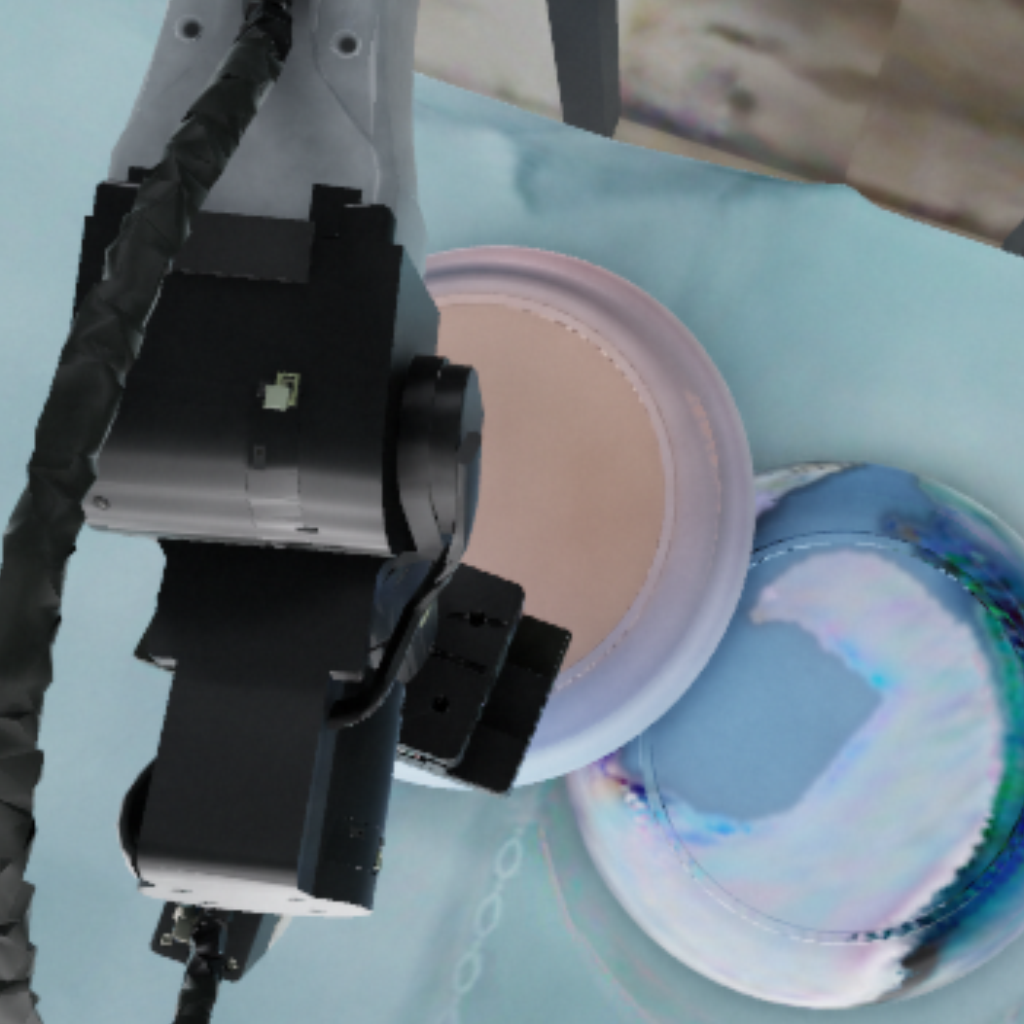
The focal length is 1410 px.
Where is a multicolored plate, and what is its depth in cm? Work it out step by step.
Location: (923, 745)
Endpoints: (715, 982), (1006, 522)
Apparent size = √((1006 - 715)² + (982 - 522)²) = 544 px
Real size ≈ 24.8 cm
Depth = focal length × real size / apparent size = 1410 × 24.8 / 544 = 64.3 cm
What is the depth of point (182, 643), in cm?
32.8
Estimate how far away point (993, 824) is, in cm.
62.7
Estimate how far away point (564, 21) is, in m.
1.16
